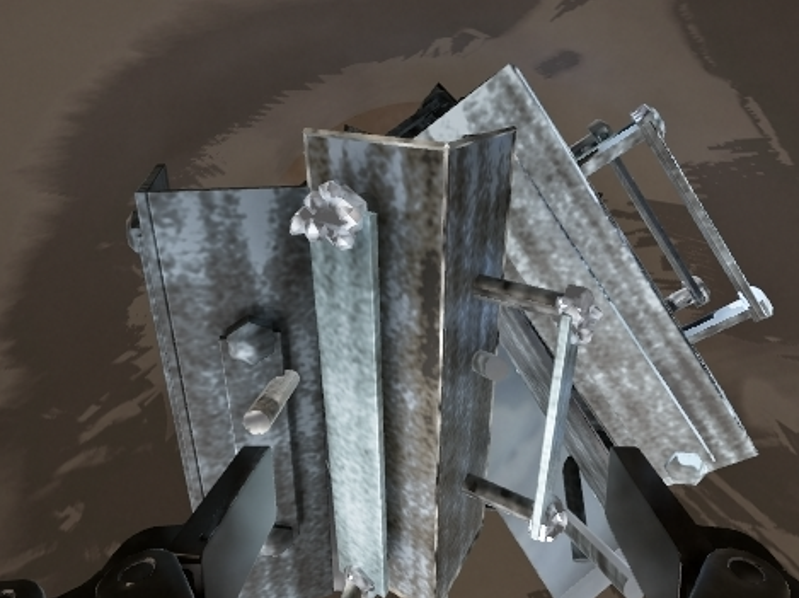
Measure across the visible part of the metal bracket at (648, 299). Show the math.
Real span ~ 17.5 cm
Edge pixels: (501, 71), (750, 458)
Apparent span = sqrt((750 - 501)**2 + (458 - 71)**2) = 460 px
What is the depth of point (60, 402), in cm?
17.0
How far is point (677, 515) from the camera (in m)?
0.097
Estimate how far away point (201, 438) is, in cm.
15.9
